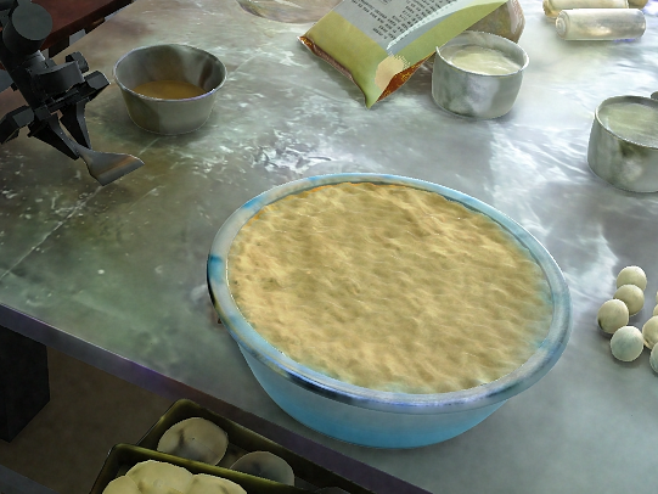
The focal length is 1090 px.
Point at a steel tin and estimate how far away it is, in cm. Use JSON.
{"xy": [623, 128], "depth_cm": 169.7}
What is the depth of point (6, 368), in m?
2.119
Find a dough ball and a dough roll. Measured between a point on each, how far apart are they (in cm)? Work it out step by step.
Dough ball: at (622, 342), depth: about 137.9 cm
Dough roll: at (630, 17), depth: about 208.1 cm
Gap in the image plane: about 60.7 cm
Depth gap = 208.1 - 137.9 = 70.2 cm
Total distance = sqrt(gap in the image plane^2 + depth gap^2) = sqrt(60.7^2 + 70.2^2) = 92.8 cm
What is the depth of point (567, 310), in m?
1.263
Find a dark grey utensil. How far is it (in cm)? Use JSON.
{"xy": [96, 163], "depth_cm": 156.8}
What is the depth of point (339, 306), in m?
1.252
